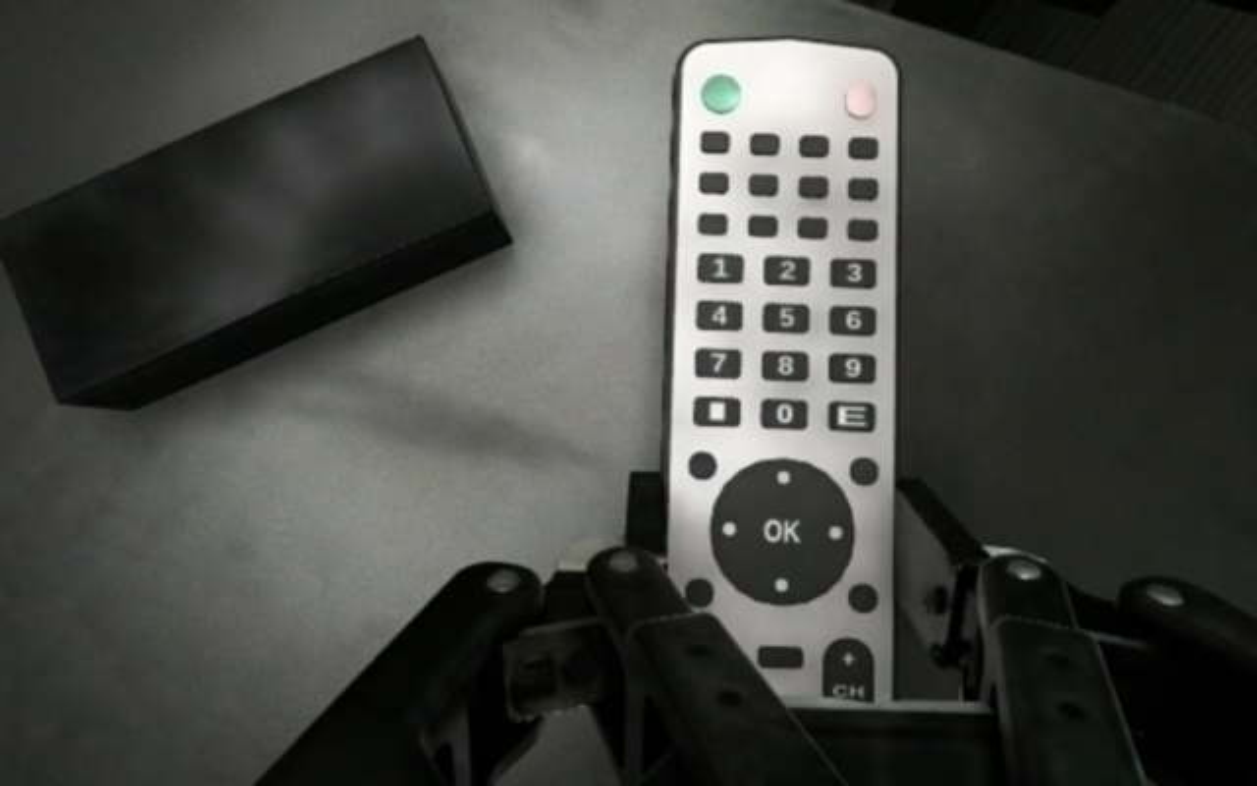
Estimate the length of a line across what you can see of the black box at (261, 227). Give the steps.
Real size ≈ 12.7 cm
Opposite edges: (29, 331), (470, 135)
Size in the image = sqrt((470 - 29)^2 + (331 - 135)^2) = 483 px
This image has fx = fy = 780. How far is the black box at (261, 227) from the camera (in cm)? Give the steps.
Depth = focal length * real size / size in the image = 780 * 12.7 / 483 = 20.5 cm
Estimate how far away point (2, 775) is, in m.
0.226
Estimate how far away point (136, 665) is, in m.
0.228
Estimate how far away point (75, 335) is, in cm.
20.6
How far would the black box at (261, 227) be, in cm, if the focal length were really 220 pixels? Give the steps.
Depth = focal length * real size / size in the image = 220 * 12.7 / 483 = 5.8 cm
